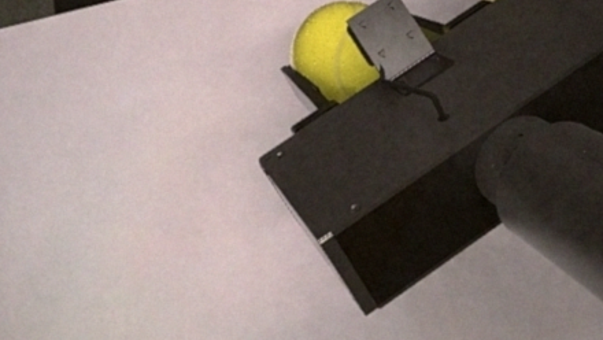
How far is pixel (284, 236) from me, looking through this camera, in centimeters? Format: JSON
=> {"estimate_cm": 47.7}
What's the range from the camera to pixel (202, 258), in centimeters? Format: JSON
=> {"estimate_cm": 47.8}
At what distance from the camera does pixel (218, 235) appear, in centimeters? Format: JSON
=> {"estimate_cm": 48.2}
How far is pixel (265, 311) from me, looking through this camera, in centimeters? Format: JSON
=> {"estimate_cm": 46.4}
